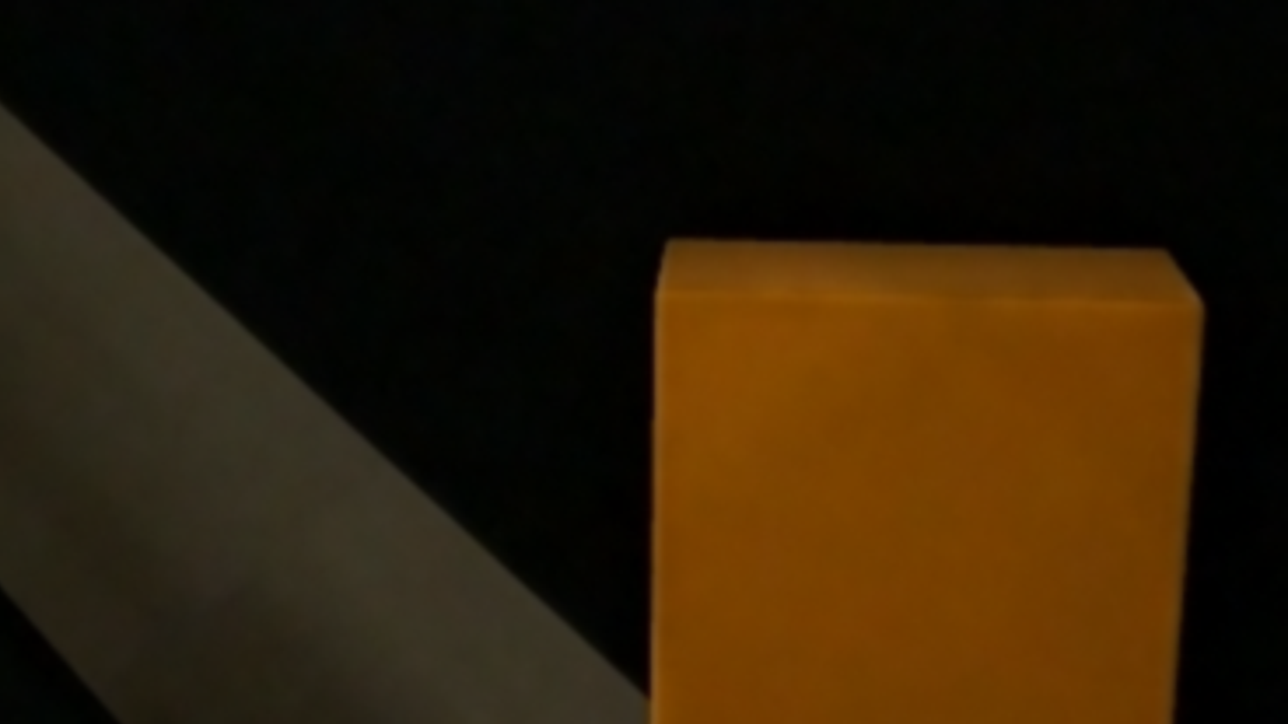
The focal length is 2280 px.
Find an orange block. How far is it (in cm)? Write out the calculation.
Pixel: (992, 515)
Edge pixels: (651, 601), (1182, 607)
Size in pixels = √((1182 − 651)² + (607 − 601)²) = 531 px
Actual size ≈ 5.2 cm
Distance from the camera = focal length × actual size ÷ size in pixels = 2280 × 5.2 ÷ 531 = 22.3 cm
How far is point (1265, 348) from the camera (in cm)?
23.8
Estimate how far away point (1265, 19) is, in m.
0.23
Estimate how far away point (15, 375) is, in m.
0.68
